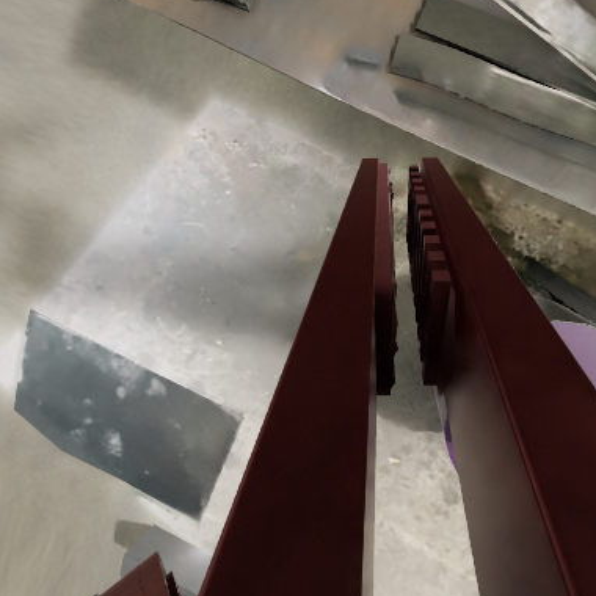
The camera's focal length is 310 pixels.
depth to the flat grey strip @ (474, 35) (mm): 265
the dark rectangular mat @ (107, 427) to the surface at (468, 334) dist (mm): 1754
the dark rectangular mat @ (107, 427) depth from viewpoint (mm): 1588
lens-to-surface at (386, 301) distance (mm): 34
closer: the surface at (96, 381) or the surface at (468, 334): surface at (468, 334)
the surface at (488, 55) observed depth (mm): 266
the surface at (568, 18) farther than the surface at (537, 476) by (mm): 197
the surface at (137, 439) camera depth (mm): 1562
